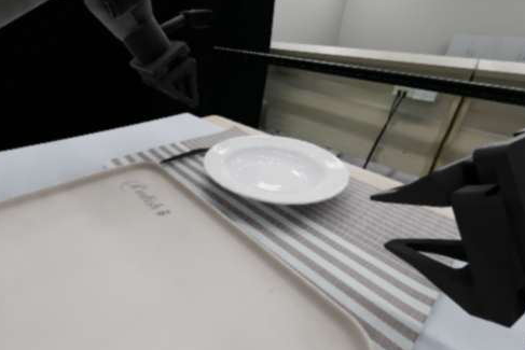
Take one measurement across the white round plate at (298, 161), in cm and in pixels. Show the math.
Real size ≈ 20.5 cm
Opposite edges: (203, 159), (349, 180)
Size in pixels = √((349 − 203)² + (180 − 159)²) = 148 px
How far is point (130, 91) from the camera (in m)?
1.582
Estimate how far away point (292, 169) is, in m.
0.441
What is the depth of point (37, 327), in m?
0.208
